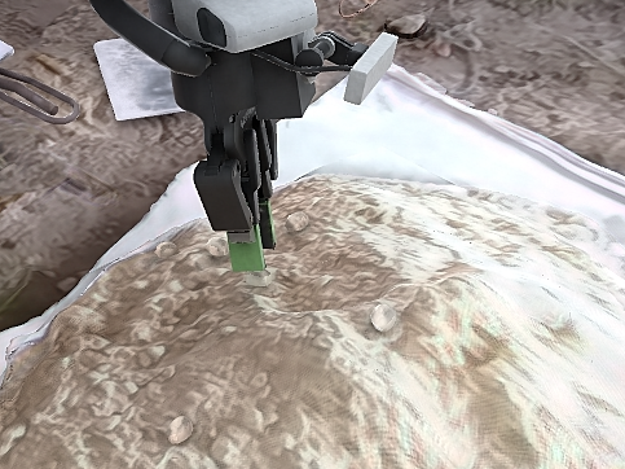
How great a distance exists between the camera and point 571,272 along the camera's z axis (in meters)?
1.133

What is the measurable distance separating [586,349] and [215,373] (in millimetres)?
265

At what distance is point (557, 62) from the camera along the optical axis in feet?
4.566

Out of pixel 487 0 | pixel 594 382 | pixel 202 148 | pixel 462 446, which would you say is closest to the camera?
pixel 462 446

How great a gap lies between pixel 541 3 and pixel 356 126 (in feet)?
0.974

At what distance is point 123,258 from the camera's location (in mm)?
1139

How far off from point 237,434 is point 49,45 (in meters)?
0.577

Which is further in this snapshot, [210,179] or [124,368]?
[124,368]

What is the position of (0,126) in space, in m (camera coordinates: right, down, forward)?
(-0.279, -0.096, 1.295)

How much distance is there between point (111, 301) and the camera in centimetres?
110.1

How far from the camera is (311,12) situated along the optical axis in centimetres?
92.6

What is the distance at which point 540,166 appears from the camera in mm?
1243

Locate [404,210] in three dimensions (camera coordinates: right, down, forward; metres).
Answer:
(0.072, -0.019, 1.149)

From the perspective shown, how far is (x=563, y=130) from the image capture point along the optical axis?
51.65 inches

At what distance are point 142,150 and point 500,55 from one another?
0.362m

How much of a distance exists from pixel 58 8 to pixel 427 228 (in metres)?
0.518

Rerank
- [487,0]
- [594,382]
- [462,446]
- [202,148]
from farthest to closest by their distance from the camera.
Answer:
[487,0], [202,148], [594,382], [462,446]

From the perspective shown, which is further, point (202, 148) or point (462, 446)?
point (202, 148)

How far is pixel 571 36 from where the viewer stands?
1.422m

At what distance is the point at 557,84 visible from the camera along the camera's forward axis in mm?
1367

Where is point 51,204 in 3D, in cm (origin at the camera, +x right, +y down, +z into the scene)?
(-22.0, -2.6, 122.4)

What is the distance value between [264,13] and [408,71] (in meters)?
0.464
